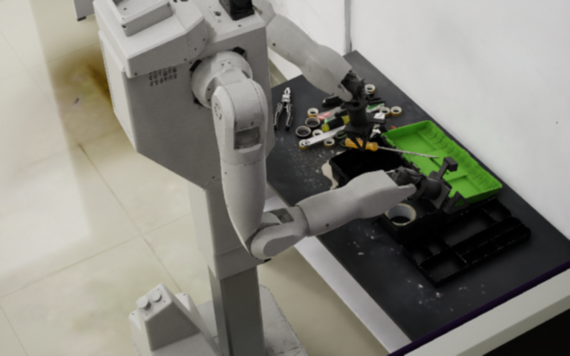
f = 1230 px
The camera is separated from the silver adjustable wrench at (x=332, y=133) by 4.0 metres.
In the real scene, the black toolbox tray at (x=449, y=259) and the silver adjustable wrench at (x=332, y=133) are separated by 0.6 metres, point to point.
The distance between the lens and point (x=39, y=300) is 4.6 metres.
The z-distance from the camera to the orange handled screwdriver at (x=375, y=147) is 3.8 metres.
